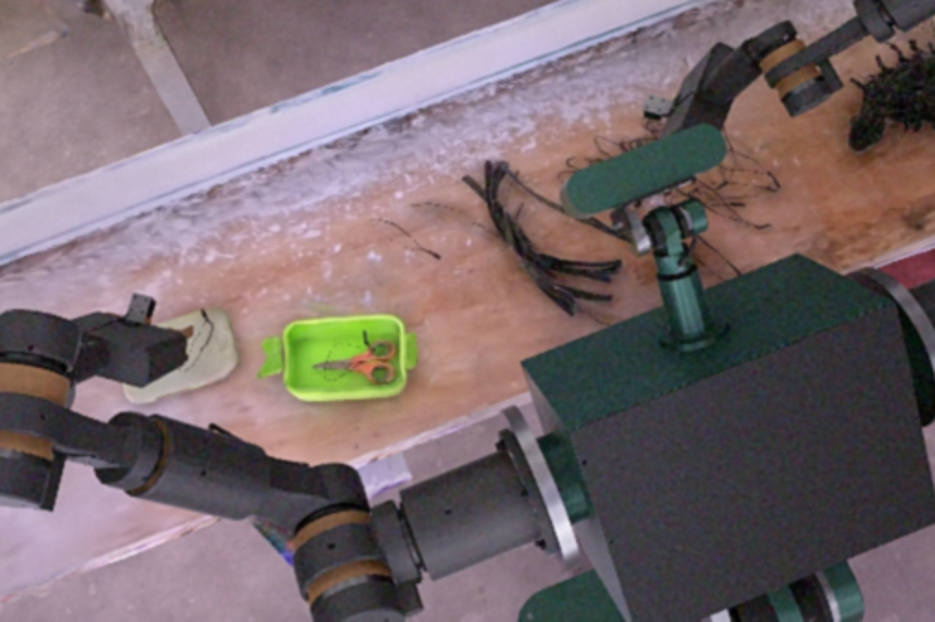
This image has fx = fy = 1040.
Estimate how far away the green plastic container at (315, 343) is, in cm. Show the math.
Real span ~ 17.9 cm
Opposite edges: (285, 360), (417, 353)
Span in pixels = sqrt((417 - 285)**2 + (360 - 353)**2) = 132 px
Depth = focal length * real span / span in pixels = 1040 * 17.9 / 132 = 141.0 cm
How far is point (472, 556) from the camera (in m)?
0.979
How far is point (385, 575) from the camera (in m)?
0.975
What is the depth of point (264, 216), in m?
1.585
